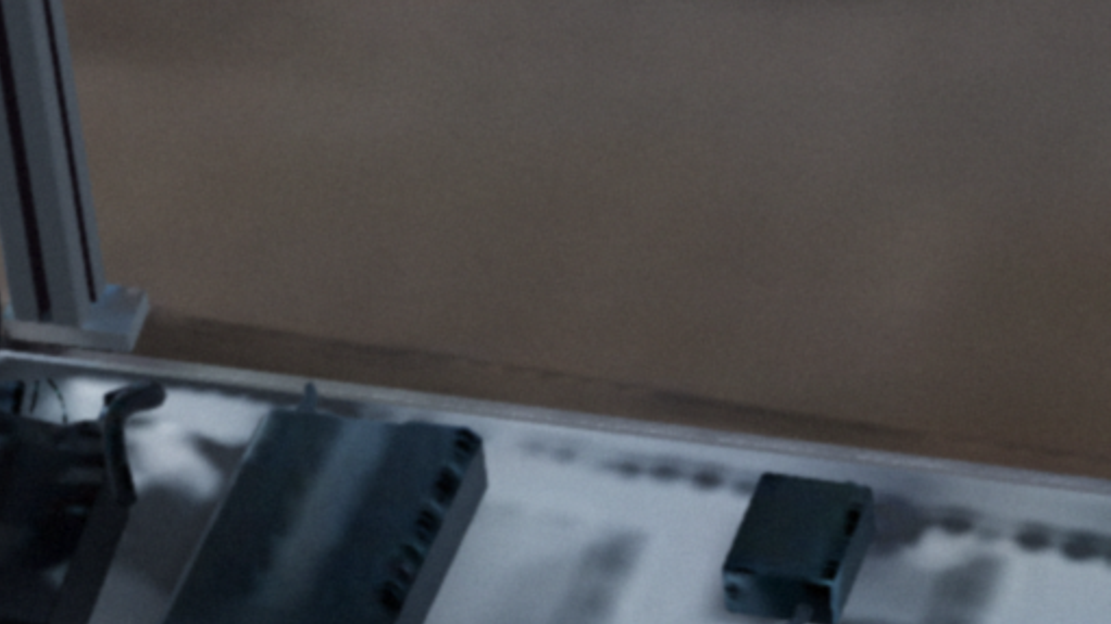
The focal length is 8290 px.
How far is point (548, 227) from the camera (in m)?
4.534
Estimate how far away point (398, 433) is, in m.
4.332
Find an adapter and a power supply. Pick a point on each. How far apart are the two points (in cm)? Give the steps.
Adapter: pixel (833, 525), depth ≈ 424.4 cm
Power supply: pixel (327, 585), depth ≈ 423.3 cm
Offset in the image plane ≈ 26.1 cm
Depth offset = 424.4 - 423.3 = 1.1 cm
Total distance = sqrt(offset in the image plane^2 + depth offset^2) = sqrt(26.1^2 + 1.1^2) = 26.1 cm
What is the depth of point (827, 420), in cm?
435.6
